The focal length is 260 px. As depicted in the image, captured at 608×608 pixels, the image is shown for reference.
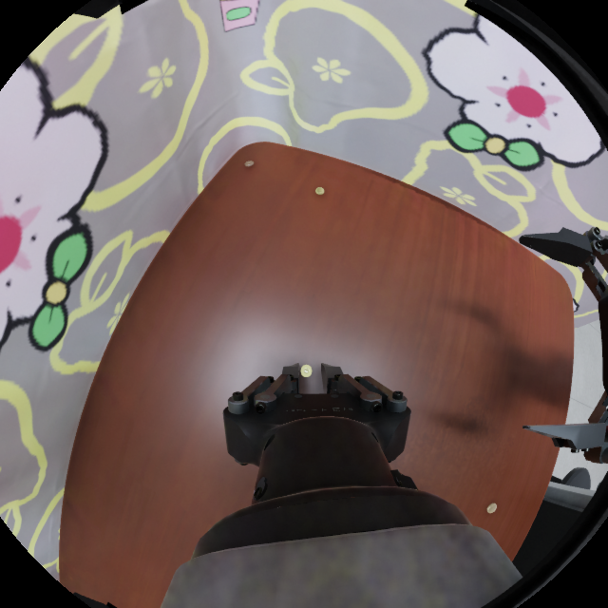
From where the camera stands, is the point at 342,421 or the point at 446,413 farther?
the point at 446,413

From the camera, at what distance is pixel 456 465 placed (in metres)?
0.194

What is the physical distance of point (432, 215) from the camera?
293 millimetres

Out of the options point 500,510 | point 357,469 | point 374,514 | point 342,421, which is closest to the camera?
point 374,514

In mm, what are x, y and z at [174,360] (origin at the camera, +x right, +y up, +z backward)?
(-129, -56, -228)

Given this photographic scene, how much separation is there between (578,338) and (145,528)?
2155mm

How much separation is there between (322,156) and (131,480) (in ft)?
1.549

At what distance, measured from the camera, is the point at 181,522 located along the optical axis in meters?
0.171

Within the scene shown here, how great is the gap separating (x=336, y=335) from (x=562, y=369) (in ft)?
1.137

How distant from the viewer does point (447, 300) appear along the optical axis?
25.3 centimetres

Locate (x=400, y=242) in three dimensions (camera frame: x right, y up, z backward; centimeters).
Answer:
(11.2, 7.1, -27.6)

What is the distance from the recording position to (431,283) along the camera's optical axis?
0.260 meters

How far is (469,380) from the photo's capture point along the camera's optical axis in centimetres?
22.4

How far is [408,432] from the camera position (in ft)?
0.684

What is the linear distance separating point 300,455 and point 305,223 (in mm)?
255

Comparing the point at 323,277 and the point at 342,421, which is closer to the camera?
the point at 342,421

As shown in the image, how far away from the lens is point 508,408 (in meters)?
0.211

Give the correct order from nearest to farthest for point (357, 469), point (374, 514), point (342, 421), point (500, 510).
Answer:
1. point (374, 514)
2. point (357, 469)
3. point (342, 421)
4. point (500, 510)

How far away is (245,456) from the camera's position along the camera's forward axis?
0.100 meters

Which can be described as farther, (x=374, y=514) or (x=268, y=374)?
(x=268, y=374)

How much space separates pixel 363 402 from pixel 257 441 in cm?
5.3

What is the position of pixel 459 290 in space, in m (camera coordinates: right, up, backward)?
(0.179, 0.016, -0.258)

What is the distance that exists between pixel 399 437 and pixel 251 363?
157 millimetres
